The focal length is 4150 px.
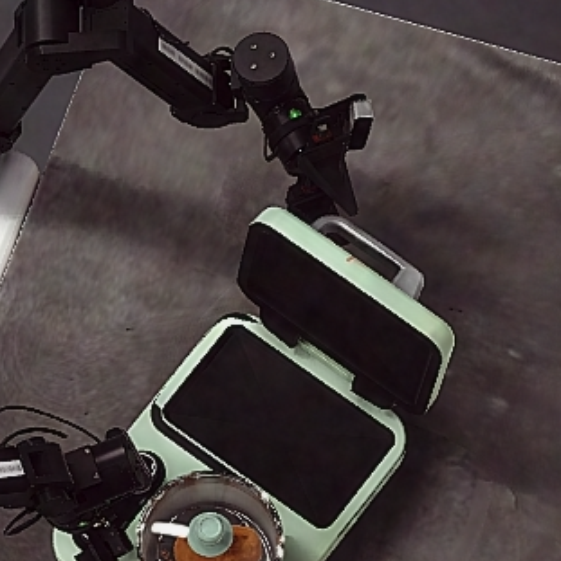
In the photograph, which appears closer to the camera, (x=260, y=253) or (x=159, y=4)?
(x=260, y=253)

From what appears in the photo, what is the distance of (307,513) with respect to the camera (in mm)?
4544

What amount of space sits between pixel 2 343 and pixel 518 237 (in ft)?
1.96

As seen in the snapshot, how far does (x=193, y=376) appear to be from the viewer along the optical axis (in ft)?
15.08

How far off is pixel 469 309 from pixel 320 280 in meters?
0.27

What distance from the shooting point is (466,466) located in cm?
461.6

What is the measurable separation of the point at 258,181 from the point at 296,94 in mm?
233

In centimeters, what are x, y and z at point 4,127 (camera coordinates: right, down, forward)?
(-30.4, -16.9, 457.5)

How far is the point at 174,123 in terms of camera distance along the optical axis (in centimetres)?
476.2

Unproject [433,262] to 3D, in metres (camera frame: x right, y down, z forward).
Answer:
(0.174, -0.020, 4.704)

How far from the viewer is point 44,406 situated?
15.210 feet

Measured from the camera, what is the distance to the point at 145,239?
4.71m

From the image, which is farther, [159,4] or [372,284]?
[159,4]

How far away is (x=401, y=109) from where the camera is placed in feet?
15.65

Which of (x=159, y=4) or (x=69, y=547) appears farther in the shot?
(x=159, y=4)

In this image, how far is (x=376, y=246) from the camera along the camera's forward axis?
4466 millimetres

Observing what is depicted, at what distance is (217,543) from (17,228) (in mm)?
510
